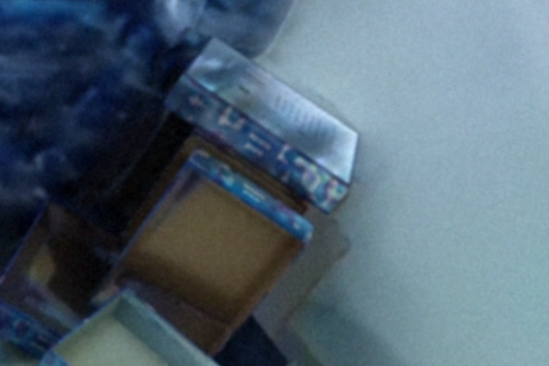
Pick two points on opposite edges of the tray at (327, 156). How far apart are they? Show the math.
Actual size ≈ 16.3 cm
Edge pixels: (186, 68), (352, 179)
Apparent size = √((352 − 186)² + (179 − 68)²) = 200 px
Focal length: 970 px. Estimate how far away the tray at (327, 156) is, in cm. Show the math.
Distance from the camera = focal length × actual size ÷ apparent size = 970 × 16.3 ÷ 200 = 79.1 cm
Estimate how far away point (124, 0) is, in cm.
81.2
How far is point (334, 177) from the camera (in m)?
0.784
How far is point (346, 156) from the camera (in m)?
0.826
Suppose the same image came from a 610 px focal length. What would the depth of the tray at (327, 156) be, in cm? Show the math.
Distance from the camera = focal length × actual size ÷ apparent size = 610 × 16.3 ÷ 200 = 49.7 cm
